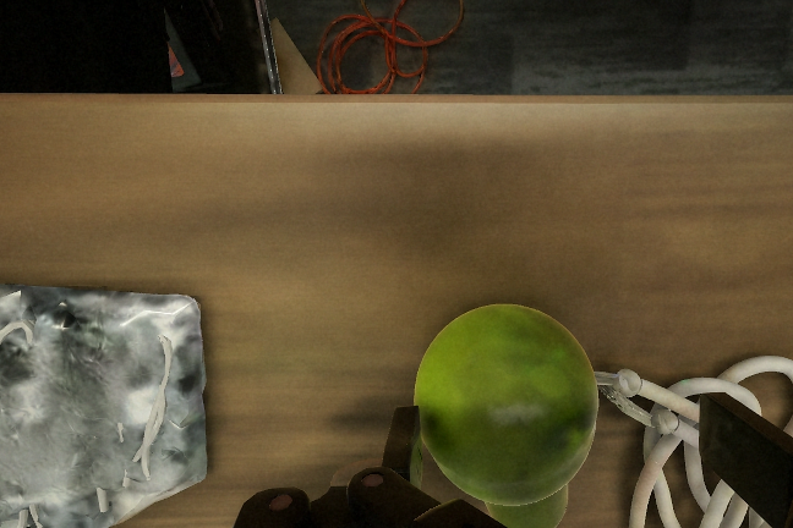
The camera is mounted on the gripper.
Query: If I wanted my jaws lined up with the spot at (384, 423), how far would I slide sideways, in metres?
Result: Left by 0.060 m
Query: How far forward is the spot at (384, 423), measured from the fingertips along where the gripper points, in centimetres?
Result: 3.9 cm
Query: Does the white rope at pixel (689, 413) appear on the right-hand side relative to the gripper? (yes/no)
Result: Yes
